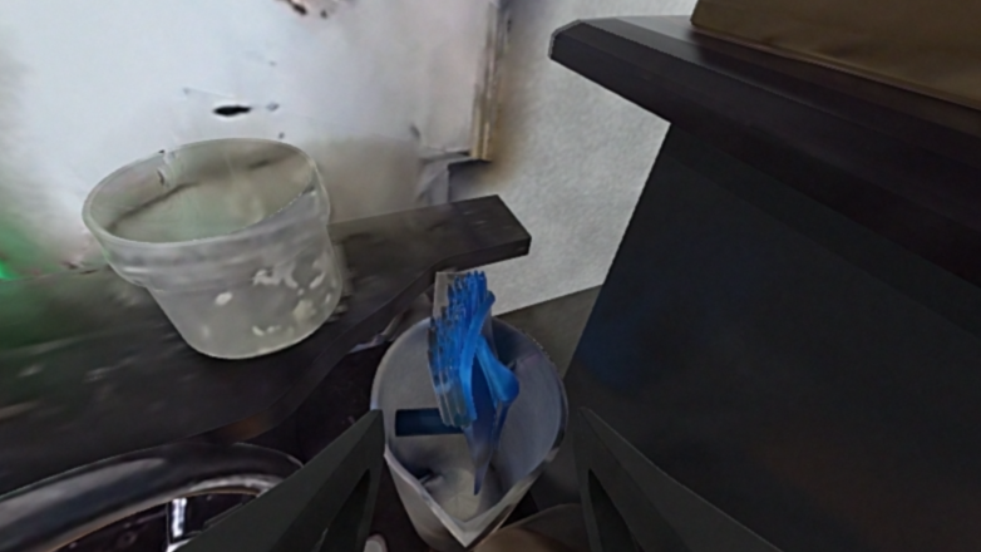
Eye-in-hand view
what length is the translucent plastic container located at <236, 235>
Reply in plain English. 10.8 centimeters or so.
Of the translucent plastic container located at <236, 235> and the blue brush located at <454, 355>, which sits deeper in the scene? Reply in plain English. Looks like the translucent plastic container.
